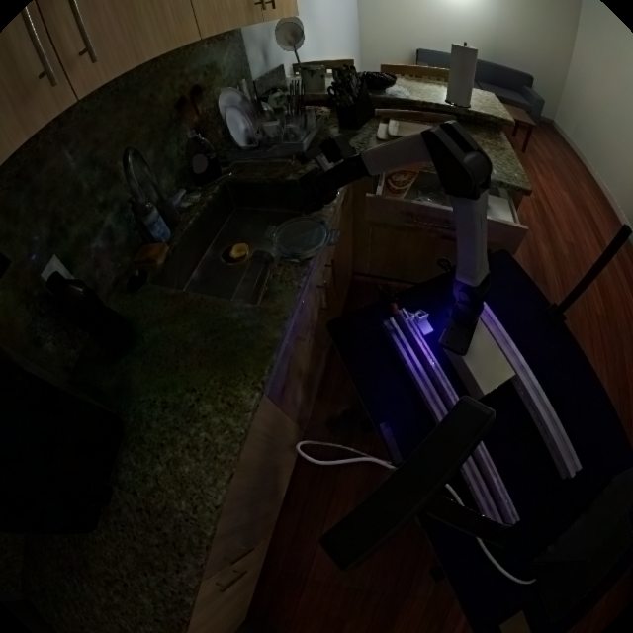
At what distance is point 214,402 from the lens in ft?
1.93

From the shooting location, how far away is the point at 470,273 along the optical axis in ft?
1.73

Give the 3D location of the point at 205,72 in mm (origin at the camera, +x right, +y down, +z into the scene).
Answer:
(-472, -1034, 876)

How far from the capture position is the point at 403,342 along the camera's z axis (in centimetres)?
71.7

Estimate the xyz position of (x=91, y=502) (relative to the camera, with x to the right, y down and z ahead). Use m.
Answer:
(-0.413, 0.342, 0.347)

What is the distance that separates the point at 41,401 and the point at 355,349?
0.71 meters

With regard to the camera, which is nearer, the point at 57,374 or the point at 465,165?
the point at 465,165

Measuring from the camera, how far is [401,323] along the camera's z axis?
2.488ft

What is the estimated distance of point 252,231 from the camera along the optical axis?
1.06 metres

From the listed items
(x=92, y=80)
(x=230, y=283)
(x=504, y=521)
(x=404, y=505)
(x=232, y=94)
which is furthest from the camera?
(x=232, y=94)

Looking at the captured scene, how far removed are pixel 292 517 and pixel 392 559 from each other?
0.53m

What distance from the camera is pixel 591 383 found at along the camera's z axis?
23.22 inches

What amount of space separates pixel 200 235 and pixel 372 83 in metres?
1.17

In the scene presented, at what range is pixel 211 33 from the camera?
48.5 cm

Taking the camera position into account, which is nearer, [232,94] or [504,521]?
[504,521]

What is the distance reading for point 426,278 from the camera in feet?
5.12

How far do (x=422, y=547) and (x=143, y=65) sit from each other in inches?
88.76

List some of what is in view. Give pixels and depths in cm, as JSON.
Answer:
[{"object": "round lid", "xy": [292, 231], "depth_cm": 81.3}, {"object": "dark bottle", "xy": [90, 307], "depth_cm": 53.7}, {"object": "blue soap bottle", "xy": [160, 230], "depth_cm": 83.0}, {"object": "paper towel roll", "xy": [464, 54], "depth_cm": 82.9}]
